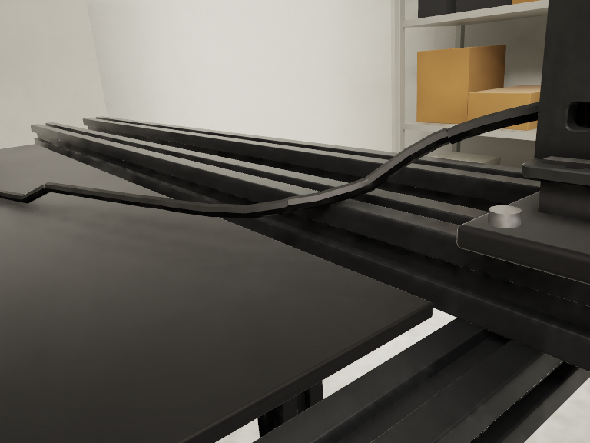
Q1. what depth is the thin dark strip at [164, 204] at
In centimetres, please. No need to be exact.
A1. 24 centimetres

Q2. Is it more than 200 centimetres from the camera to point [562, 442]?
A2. no

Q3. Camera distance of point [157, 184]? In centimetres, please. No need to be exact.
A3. 36 centimetres

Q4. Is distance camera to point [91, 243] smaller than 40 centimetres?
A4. yes

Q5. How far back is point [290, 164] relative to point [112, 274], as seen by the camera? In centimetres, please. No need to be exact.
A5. 14 centimetres

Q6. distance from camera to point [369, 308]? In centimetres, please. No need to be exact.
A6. 16 centimetres

